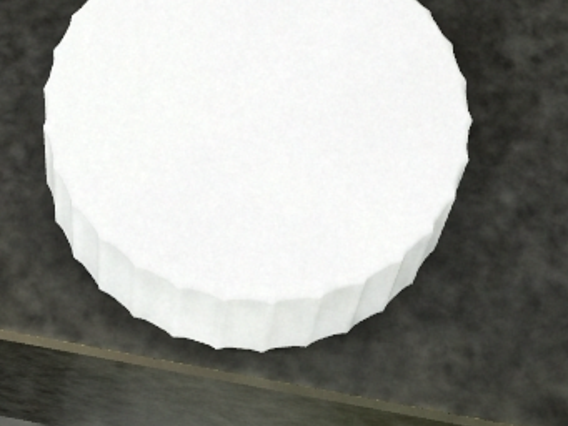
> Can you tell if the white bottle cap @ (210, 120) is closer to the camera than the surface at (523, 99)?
yep
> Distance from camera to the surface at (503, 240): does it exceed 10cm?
yep
